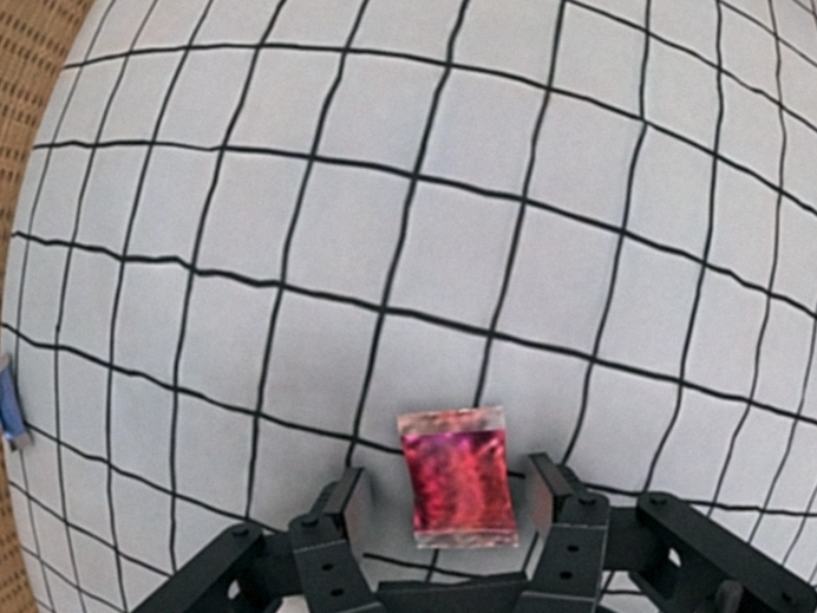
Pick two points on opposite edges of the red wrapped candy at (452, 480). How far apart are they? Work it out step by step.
True span: about 3.2 cm
Edge pixels: (412, 485), (506, 475)
Span in pixels = sqrt((506 - 412)^2 + (485 - 475)^2) = 95 px
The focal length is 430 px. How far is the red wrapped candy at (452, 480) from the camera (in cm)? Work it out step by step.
Distance from the camera = focal length * true span / span in pixels = 430 * 3.2 / 95 = 14.5 cm
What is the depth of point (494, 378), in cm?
14.6
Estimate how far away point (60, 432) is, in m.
0.15
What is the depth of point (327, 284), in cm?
14.2
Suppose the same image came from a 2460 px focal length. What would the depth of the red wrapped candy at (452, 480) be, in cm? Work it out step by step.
Distance from the camera = focal length * true span / span in pixels = 2460 * 3.2 / 95 = 82.9 cm
